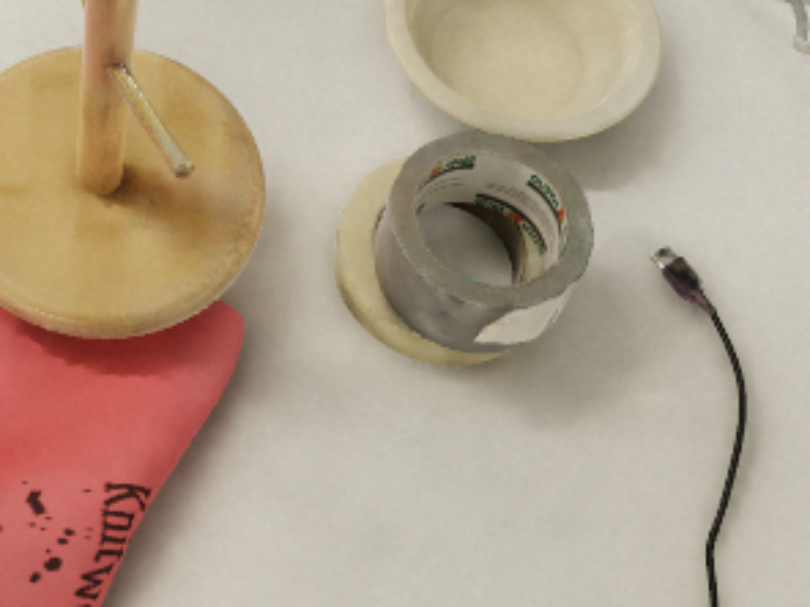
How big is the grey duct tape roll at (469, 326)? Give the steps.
Physical size: about 11.2 cm
Edges: (431, 341), (529, 145)
Size in the image = sqrt((529 - 431)^2 + (341 - 145)^2) = 219 px
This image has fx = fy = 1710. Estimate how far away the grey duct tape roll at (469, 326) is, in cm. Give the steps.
Depth = focal length * physical size / size in the image = 1710 * 11.2 / 219 = 87.5 cm
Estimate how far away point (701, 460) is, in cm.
86.4
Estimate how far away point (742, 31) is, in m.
1.022
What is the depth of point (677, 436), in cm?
87.1
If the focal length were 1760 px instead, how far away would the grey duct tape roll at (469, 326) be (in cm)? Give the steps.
Depth = focal length * physical size / size in the image = 1760 * 11.2 / 219 = 90.0 cm
